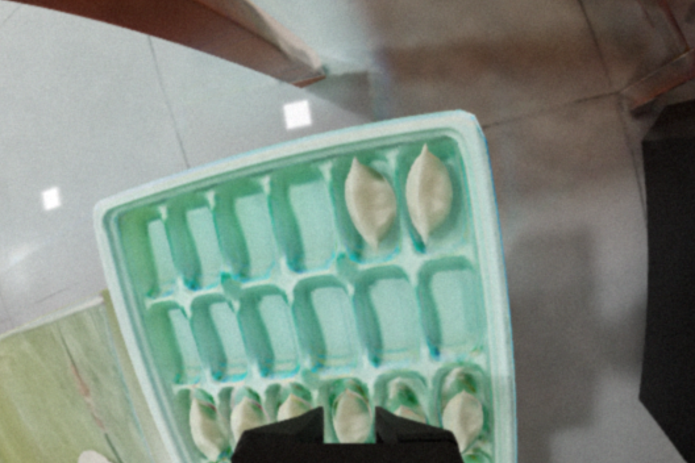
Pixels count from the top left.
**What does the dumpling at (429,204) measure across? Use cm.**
2.3

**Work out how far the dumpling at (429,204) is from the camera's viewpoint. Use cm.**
20.9

